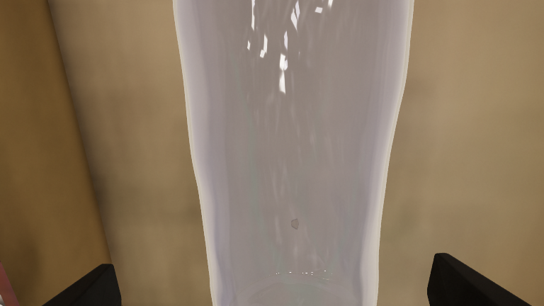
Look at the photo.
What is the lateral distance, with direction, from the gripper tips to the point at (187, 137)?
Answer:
left: 3.1 centimeters
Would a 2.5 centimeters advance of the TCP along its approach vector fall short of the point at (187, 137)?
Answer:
yep
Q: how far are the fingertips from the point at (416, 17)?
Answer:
9.3 centimeters
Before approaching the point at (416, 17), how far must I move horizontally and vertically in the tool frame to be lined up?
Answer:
right: 4.7 centimeters, then up: 5.3 centimeters
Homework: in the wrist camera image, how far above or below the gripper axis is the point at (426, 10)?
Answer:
up: 5.5 centimeters
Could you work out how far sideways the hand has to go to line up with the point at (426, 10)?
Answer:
right: 5.0 centimeters
